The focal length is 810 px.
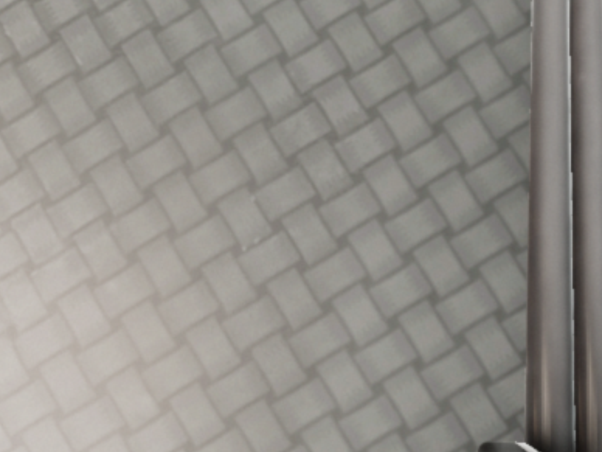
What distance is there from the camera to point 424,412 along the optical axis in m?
0.173

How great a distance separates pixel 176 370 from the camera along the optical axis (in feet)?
0.572

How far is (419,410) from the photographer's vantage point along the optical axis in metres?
0.173

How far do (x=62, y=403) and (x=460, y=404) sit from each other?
85mm

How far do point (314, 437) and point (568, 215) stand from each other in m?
0.080

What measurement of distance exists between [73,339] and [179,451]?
33 mm

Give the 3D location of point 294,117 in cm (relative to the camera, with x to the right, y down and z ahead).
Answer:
(-0.2, -2.4, 17.9)

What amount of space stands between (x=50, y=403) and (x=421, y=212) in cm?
9.1

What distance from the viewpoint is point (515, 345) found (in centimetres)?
17.4

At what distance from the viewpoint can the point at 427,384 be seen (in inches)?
6.83

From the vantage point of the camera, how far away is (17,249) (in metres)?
0.177

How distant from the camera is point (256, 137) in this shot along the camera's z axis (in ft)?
0.585

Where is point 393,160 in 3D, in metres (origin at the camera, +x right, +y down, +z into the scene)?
(0.020, -0.014, 0.178)

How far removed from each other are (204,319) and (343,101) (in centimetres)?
5.7

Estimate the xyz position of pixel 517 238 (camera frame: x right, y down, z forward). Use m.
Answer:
(0.047, 0.003, 0.176)

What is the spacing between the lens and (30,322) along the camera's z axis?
0.578 feet

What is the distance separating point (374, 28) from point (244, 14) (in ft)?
0.096

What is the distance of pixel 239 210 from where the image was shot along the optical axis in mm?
177
